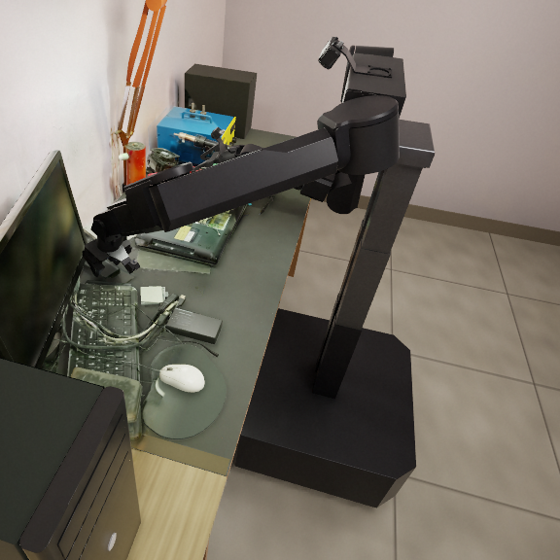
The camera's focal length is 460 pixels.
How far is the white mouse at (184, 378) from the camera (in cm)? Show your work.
True size ≈ 9.3 cm
Edges: (160, 378), (203, 378)
Apparent size = 203 - 160 = 43 px
Depth = focal length · true size / apparent size = 460 · 9.3 / 43 = 99.5 cm
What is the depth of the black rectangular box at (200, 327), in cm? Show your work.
True size ≈ 12.7 cm
Edges: (169, 319), (219, 332)
Apparent size = √((219 - 169)² + (332 - 319)²) = 52 px
Depth = focal length · true size / apparent size = 460 · 12.7 / 52 = 112.3 cm
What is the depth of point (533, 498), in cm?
161.5
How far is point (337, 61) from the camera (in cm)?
248.3
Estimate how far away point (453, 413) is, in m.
1.858
